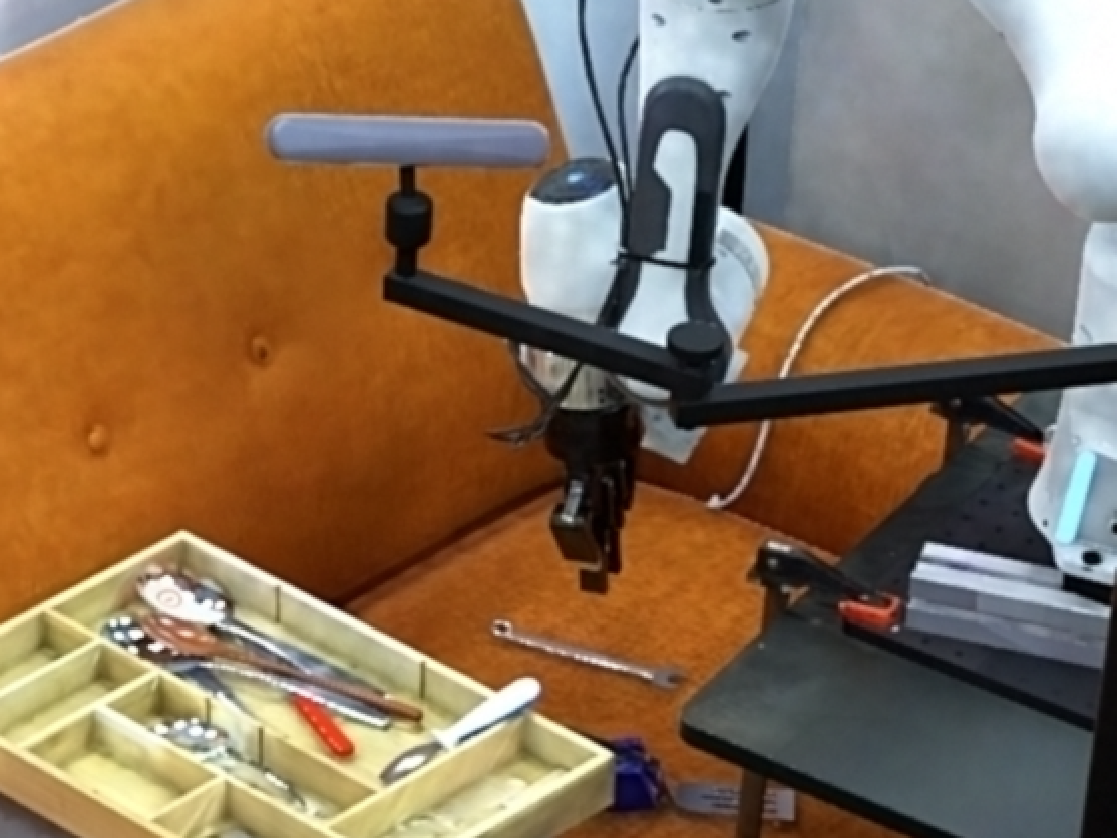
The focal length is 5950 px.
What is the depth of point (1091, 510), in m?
4.09
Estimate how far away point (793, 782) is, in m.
4.03
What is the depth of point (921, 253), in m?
4.96
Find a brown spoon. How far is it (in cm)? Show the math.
Location: (169, 628)
Edge pixels: (140, 621), (422, 715)
Span in the image = √((422 − 140)² + (715 − 621)²) = 297 px
Real span ≈ 23.2 cm
Distance from the camera = focal length × real span ÷ span in the image = 5950 × 23.2 ÷ 297 = 464.8 cm
